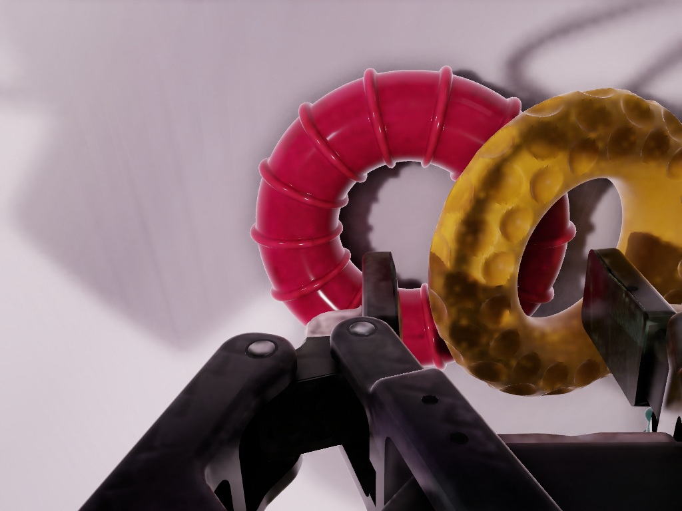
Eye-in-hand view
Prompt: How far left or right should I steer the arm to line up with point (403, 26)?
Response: Something like 2.0 cm to the left.

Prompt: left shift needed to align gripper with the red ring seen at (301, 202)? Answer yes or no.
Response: yes

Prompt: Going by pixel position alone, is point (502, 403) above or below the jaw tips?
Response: In the photo, point (502, 403) is below the jaw tips.

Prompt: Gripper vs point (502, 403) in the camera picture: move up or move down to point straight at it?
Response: Direction: down.

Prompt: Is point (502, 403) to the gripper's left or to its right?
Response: I'd say right.

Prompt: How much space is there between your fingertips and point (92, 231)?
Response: My estimate: 13.7 cm.

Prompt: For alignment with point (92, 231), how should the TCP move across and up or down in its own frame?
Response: You'd move 12.3 cm to the left and 1.0 cm down.

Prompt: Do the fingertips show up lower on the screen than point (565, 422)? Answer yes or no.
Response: No.

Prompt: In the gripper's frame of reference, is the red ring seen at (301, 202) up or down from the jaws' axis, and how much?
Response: Roughly 1.2 cm up.

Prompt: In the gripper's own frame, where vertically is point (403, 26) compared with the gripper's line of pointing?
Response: A correction of 5.7 cm up.

